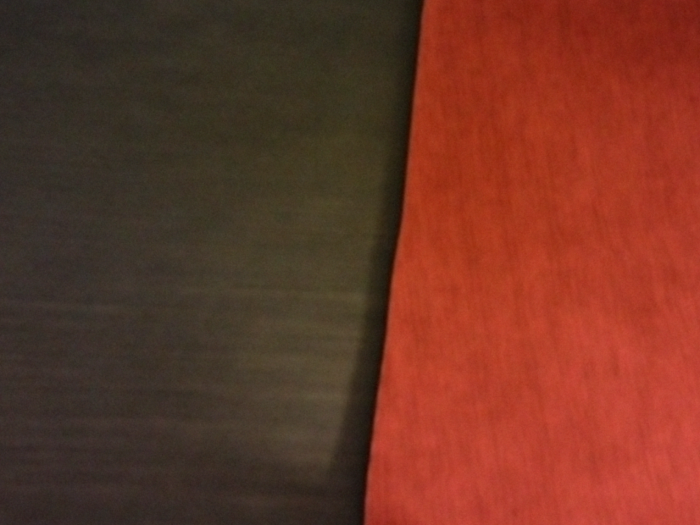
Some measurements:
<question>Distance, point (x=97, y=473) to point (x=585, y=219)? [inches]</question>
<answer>approximately 2.4 inches</answer>
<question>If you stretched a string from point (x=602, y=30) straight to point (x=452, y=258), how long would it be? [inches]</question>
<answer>approximately 1.5 inches</answer>
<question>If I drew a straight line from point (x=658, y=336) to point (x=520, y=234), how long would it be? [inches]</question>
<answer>approximately 0.8 inches</answer>
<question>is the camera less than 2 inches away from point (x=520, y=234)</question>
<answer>no</answer>
